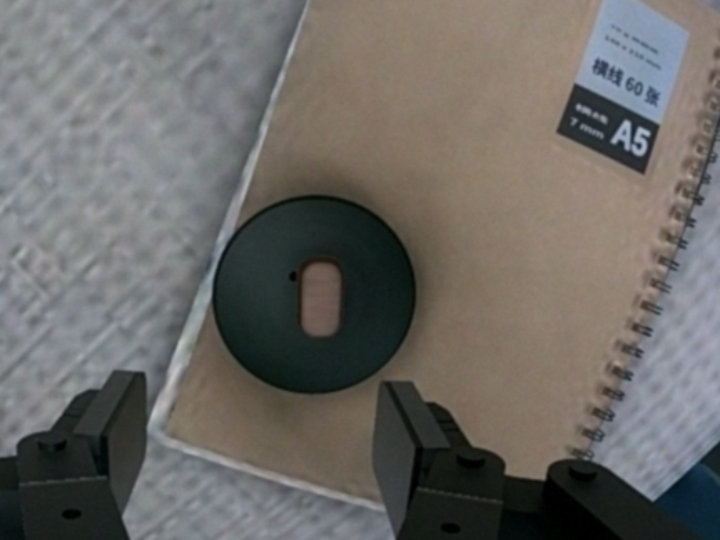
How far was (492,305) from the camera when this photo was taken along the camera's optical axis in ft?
0.746

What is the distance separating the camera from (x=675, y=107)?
0.731 feet

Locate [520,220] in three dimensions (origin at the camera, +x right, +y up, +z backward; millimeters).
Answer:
(53, 16, -223)

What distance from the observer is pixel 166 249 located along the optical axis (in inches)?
8.59

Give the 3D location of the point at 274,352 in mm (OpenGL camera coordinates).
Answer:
(-25, -25, -205)

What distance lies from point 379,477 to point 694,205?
0.168m

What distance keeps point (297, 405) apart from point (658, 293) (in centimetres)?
13.4

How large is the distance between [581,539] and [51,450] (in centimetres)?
8.7

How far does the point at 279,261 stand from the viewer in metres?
0.199

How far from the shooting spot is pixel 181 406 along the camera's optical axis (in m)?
0.221

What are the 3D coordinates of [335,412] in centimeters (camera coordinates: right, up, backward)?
(-0.8, -4.8, -22.8)

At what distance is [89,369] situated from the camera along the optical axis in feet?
0.731

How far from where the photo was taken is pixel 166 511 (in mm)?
237

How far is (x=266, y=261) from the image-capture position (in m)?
0.199

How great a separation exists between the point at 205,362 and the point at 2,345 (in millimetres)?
74

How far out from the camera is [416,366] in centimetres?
22.8
